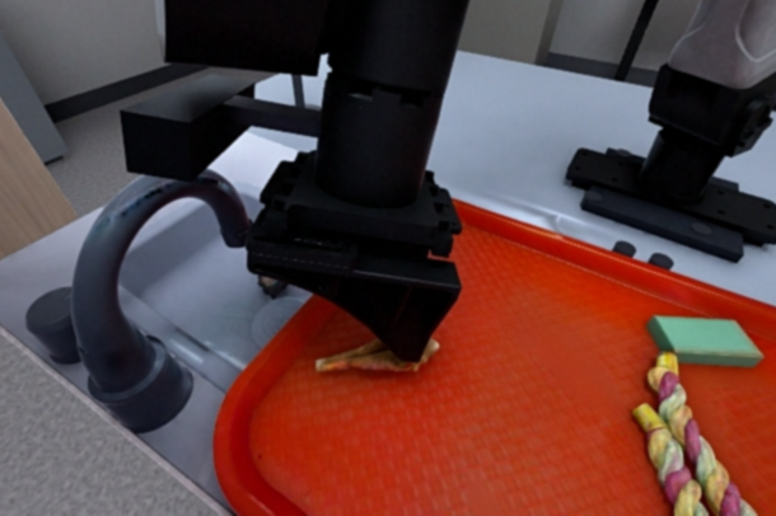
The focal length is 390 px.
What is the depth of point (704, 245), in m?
0.373
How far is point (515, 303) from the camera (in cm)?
31.5
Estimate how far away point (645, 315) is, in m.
0.308
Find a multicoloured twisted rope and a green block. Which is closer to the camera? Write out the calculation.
Multicoloured twisted rope: pixel (725, 500), depth ~ 20.3 cm
Green block: pixel (721, 334), depth ~ 28.0 cm
Compare the depths: 20.3 < 28.0
Answer: multicoloured twisted rope
